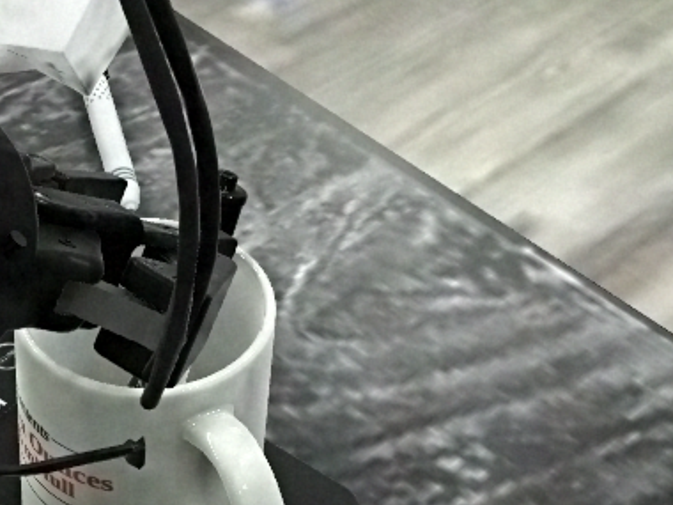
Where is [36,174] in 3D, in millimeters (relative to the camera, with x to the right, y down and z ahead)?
(-87, -22, 604)

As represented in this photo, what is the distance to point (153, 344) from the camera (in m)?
0.536

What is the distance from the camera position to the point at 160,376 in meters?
0.486

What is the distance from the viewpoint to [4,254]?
50.6 centimetres

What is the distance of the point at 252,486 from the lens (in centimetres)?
62.1

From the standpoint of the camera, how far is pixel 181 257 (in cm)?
45.0

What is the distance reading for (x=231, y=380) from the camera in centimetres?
63.4

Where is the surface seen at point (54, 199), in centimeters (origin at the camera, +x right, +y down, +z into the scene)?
(-7.5, -1.4, 55.6)

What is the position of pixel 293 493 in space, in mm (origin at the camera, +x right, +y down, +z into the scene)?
(-15, 83, 726)

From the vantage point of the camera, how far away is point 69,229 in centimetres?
55.9

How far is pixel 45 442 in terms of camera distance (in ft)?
2.143

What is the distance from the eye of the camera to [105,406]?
62.7 centimetres

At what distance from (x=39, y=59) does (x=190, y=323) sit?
6.8 cm
